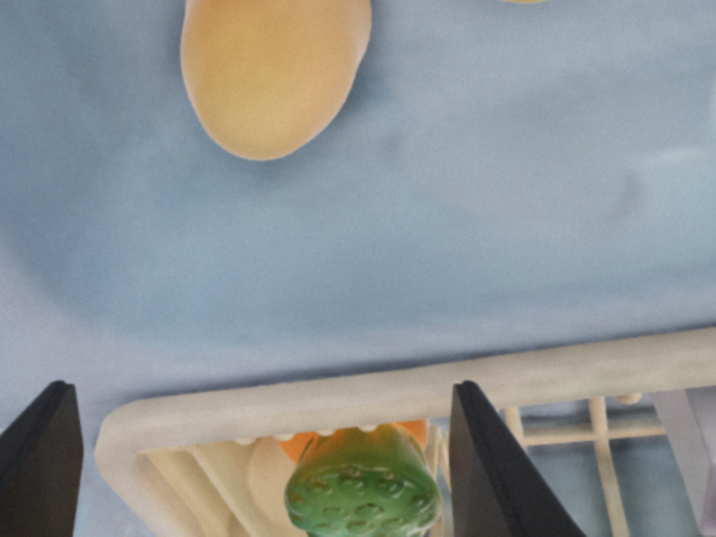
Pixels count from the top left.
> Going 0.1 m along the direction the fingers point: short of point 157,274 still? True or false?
False.
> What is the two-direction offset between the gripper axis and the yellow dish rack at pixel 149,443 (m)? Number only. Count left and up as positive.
[0.026, -0.031]
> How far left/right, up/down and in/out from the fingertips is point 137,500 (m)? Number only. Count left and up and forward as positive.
[0.033, -0.053, 0.048]
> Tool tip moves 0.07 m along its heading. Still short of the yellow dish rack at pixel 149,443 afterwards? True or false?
False.
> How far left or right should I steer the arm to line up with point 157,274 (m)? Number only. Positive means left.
0.026
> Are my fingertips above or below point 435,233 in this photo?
Below.
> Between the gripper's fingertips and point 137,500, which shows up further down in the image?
Point 137,500.
